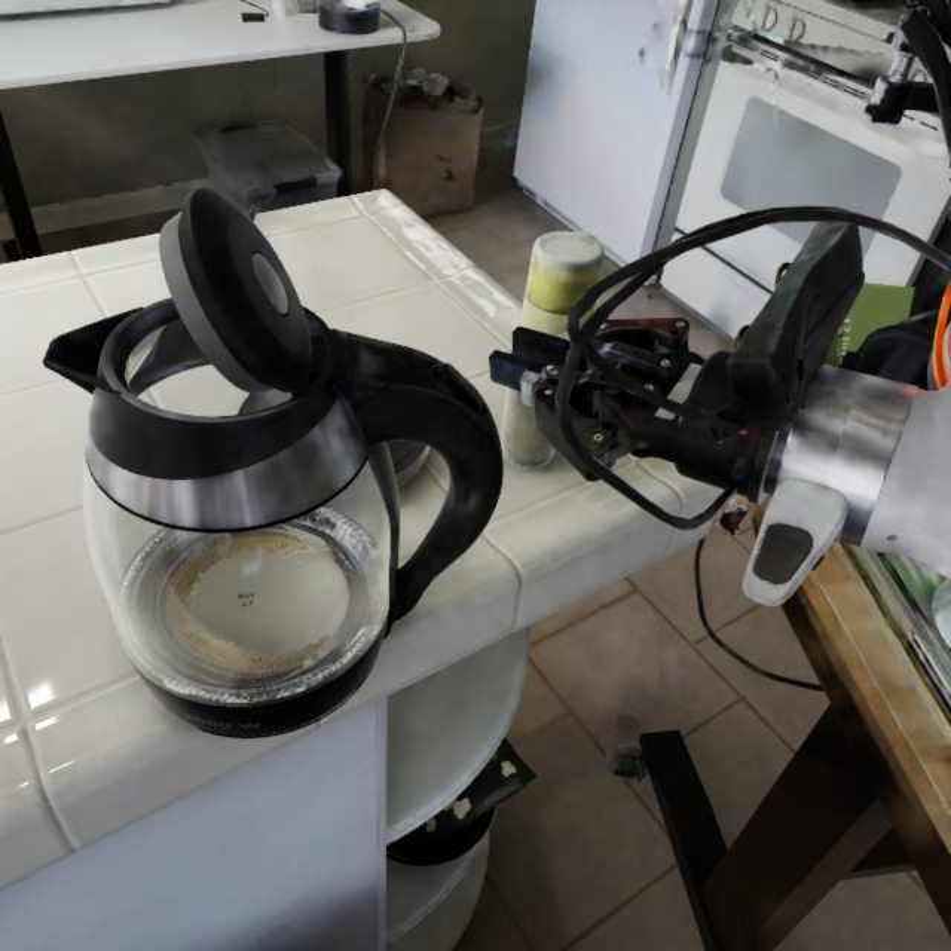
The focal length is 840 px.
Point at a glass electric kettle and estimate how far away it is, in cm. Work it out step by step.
Location: (213, 412)
Edges: (56, 337), (405, 613)
Apparent span = sqrt((405 - 56)^2 + (613 - 337)^2) = 445 px
True span: about 24.2 cm
Distance = focal length * true span / apparent span = 840 * 24.2 / 445 = 45.7 cm
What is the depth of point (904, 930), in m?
1.319
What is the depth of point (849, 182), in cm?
201.3
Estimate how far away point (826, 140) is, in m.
2.033
